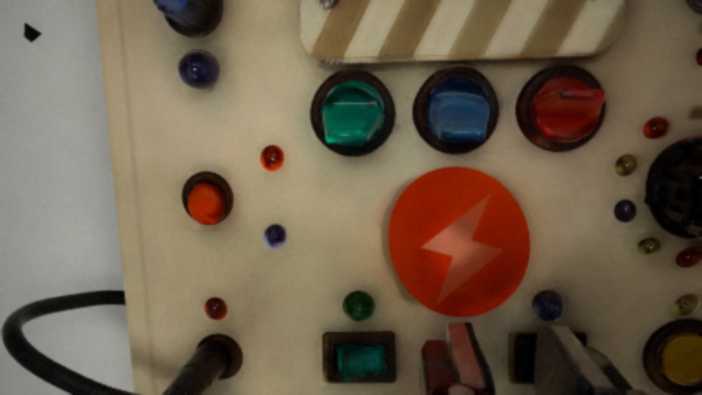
1. How far does the hand have to reach forward to get level with point (320,21)? Measure in millimetres. Tell me briefly.
6 millimetres along the approach axis.
2. How much lateral travel brings the tool tip in line with point (194,332)? Measure in millimetres. Tell me briefly.
Around 89 millimetres left.
3. Based on the hand-eye camera, up or down to aim at point (320,21)? Tell me briefly.
Looks like up.
4. What planar move lines the claw up with point (217,137), no forward motion? Measure in millimetres. Tell me briefly.
Approximately 79 millimetres left and 59 millimetres up.
5. How far does point (194,332) lie from the point of view of this shot? Measure in millimetres. Answer in a sentence.
Its depth is about 176 millimetres.
6. how far ahead along the gripper direction is point (217,137)
Measure in millimetres. Tell me briefly.
About 10 millimetres.
